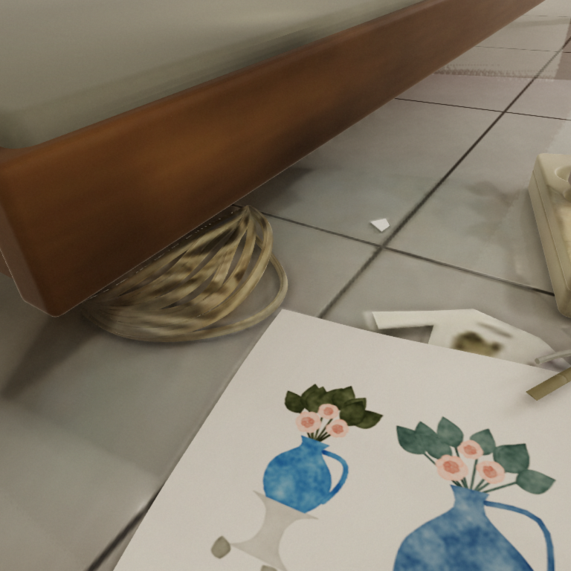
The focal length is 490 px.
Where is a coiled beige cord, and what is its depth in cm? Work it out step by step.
Pixel: (140, 305)
Edges: (126, 337), (272, 250)
Apparent span = sqrt((272 - 126)^2 + (337 - 250)^2) = 170 px
Real span: about 12.4 cm
Depth = focal length * real span / apparent span = 490 * 12.4 / 170 = 35.7 cm
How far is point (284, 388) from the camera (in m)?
0.302
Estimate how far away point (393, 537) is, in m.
0.227
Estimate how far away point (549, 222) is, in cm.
40.6
